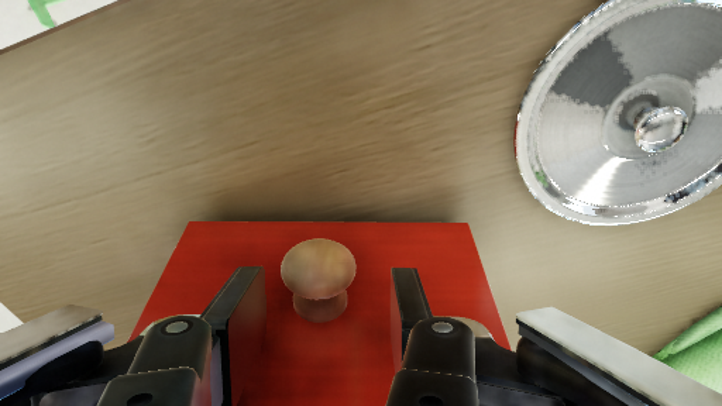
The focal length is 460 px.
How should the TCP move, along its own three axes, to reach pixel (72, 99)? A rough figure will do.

10 cm left, 6 cm up, 4 cm forward

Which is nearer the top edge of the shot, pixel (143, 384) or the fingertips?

the fingertips

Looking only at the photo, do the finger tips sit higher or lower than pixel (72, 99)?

lower

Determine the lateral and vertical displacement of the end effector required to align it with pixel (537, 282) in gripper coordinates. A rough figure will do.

9 cm right, 3 cm down

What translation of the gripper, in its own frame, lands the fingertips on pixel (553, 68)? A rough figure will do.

8 cm right, 7 cm up, 4 cm forward

